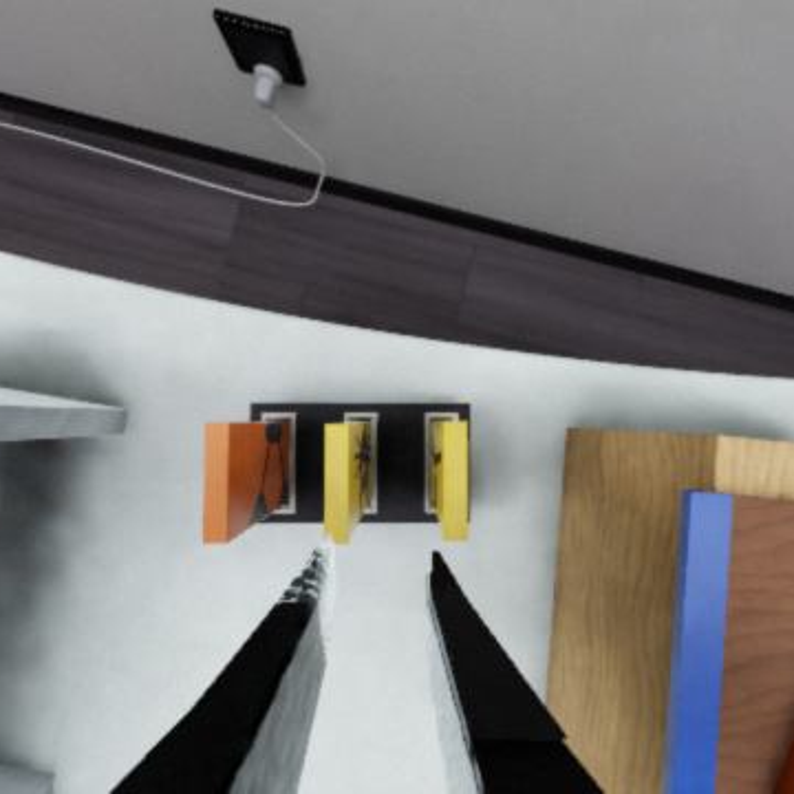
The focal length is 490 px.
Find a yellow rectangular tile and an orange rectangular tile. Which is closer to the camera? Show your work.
Yellow rectangular tile: pixel (444, 440), depth ≈ 13.9 cm
Orange rectangular tile: pixel (254, 473), depth ≈ 16.0 cm
Depths: 13.9 < 16.0
Closer: yellow rectangular tile
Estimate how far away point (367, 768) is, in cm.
23.0
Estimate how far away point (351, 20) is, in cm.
50.0
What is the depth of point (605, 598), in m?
0.18
